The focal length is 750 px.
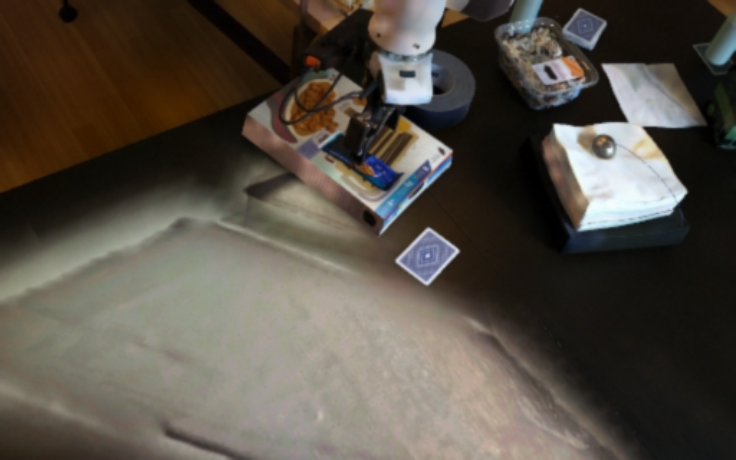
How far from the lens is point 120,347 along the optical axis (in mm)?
1005

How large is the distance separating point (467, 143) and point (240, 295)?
49.0 centimetres

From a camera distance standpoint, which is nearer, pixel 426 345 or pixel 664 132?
pixel 426 345

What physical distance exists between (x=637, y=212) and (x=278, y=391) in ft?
2.05

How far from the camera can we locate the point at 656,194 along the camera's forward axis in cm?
117.2

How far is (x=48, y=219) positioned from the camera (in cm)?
110.1

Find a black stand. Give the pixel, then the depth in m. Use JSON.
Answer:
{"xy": [531, 155], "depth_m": 1.268}

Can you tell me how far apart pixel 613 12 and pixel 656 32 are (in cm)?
9.8

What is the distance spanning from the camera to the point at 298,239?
1.14m

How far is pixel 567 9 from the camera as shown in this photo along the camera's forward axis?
5.106ft

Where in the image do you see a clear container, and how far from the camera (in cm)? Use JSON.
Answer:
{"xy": [541, 43], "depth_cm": 137.7}

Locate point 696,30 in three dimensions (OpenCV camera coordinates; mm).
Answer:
(692, -419, 1577)

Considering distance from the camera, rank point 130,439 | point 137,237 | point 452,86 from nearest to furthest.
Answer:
point 130,439 → point 137,237 → point 452,86

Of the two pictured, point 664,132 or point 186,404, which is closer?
point 186,404

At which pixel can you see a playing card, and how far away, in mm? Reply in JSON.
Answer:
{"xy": [430, 250], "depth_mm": 1162}

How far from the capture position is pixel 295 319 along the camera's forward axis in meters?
1.06

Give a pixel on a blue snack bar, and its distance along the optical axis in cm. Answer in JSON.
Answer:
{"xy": [385, 177], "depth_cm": 116.1}

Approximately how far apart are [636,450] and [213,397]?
1.894ft

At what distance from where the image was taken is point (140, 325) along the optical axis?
102.6 centimetres

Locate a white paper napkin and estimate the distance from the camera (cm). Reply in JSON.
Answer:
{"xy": [638, 97], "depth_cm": 143.0}

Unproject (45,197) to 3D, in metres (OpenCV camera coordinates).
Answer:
(-0.483, -0.048, 1.121)

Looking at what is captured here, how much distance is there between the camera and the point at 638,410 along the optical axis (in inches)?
41.72
